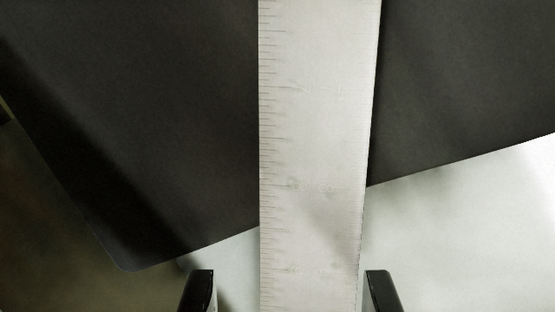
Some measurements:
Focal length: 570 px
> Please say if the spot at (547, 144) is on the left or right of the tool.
From what I can see, right.
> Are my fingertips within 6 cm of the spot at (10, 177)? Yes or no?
No.
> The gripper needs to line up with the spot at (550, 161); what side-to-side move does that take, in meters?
Looks like 0.071 m right.
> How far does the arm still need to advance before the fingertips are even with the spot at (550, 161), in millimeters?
Close to 8 mm.
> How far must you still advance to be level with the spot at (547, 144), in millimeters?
The spot at (547, 144): 8 mm.
